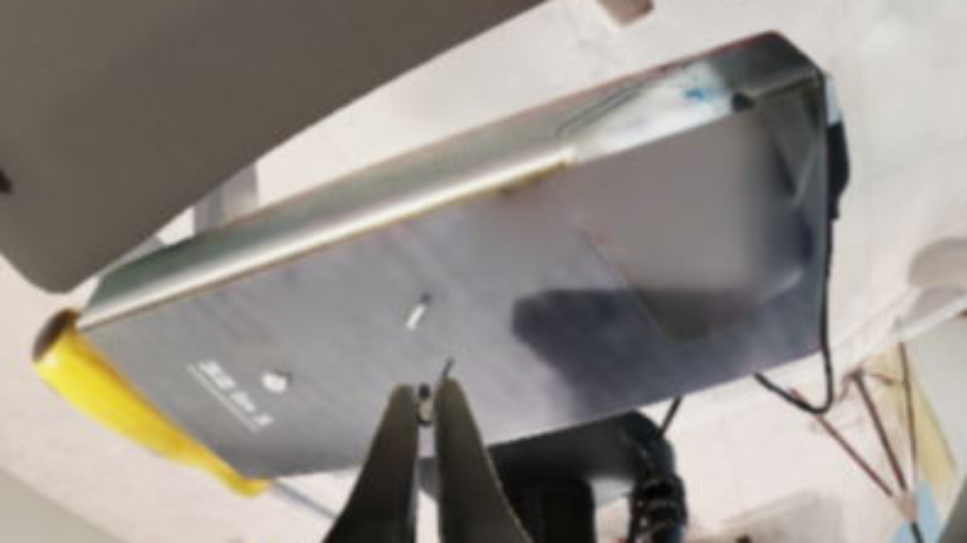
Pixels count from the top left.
sideways offset of the grey case sleeve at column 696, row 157 from fingertips: 5 centimetres right
